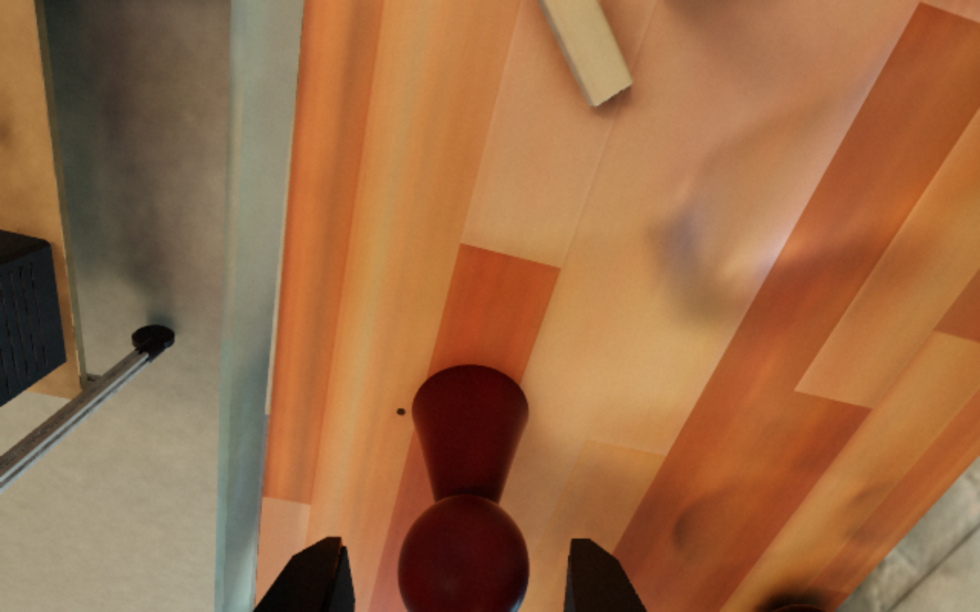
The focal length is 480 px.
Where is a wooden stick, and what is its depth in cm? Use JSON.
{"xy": [581, 29], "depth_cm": 10.6}
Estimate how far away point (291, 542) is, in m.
0.19
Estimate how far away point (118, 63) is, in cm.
59.6
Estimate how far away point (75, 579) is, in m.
1.02
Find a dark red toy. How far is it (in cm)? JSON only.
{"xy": [438, 562], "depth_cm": 10.1}
